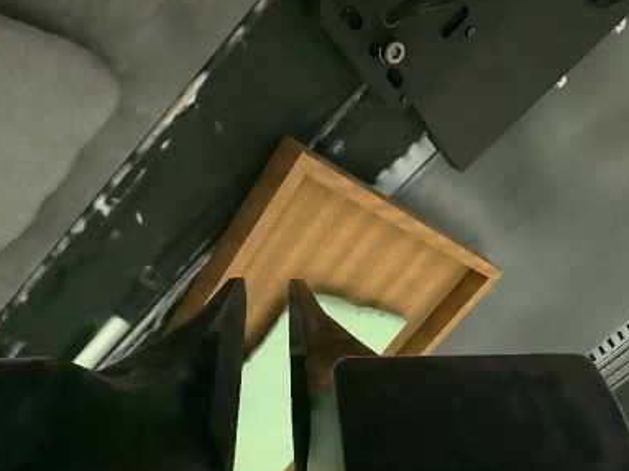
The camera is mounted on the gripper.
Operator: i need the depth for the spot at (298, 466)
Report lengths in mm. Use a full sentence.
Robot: From where the picture was taken, the spot at (298, 466) is about 102 millimeters away.
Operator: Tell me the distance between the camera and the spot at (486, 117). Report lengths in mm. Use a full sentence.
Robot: The spot at (486, 117) appears at a camera distance of 264 millimeters.
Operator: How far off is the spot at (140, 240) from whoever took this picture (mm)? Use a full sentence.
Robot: Judging by eye, the spot at (140, 240) is 239 millimeters from the camera.
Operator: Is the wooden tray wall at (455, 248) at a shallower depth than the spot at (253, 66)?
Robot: nope
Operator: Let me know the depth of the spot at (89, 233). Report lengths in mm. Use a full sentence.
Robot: The z-distance from the camera to the spot at (89, 233) is 227 millimeters.
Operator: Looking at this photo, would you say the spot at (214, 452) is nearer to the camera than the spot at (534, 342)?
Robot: yep
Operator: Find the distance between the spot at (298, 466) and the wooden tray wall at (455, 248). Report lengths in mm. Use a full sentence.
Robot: The distance of the spot at (298, 466) from the wooden tray wall at (455, 248) is about 213 millimeters.
